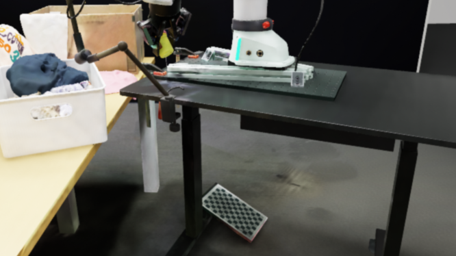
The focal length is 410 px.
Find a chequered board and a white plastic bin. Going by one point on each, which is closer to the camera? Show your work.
Chequered board: pixel (216, 207), depth ≈ 198.2 cm
White plastic bin: pixel (5, 116), depth ≈ 102.9 cm
Comparison: 102.9 < 198.2
Closer: white plastic bin
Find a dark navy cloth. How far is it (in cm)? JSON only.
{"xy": [29, 67], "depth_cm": 123.6}
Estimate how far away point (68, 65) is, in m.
1.402
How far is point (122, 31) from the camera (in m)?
1.727
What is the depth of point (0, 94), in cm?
121.2
